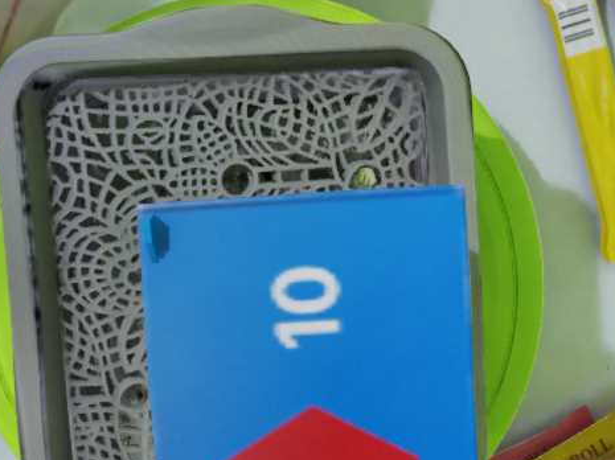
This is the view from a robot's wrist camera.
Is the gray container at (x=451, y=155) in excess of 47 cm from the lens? no
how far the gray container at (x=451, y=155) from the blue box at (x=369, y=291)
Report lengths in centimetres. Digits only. 19.6
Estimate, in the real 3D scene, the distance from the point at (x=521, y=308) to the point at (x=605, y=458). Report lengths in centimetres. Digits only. 11.5
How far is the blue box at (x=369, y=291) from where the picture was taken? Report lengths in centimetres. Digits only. 12.3
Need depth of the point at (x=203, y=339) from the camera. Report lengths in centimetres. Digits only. 12.5
